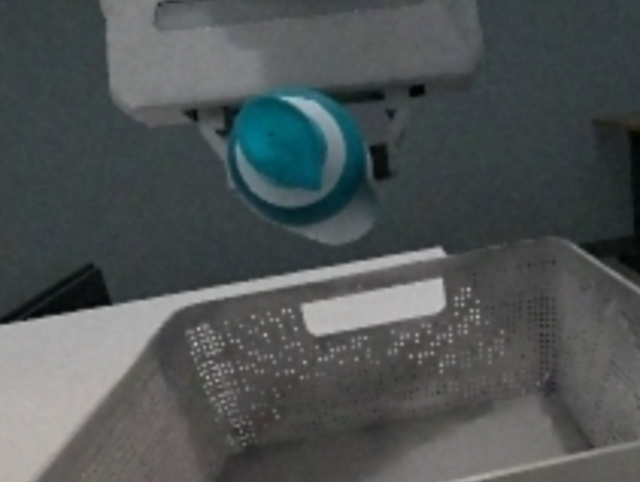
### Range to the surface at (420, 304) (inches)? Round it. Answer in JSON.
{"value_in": 34}

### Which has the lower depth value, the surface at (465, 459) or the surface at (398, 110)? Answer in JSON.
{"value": "surface at (398, 110)"}

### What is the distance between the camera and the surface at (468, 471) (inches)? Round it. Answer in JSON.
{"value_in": 18}

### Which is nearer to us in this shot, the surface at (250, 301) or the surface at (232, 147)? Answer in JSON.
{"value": "surface at (232, 147)"}

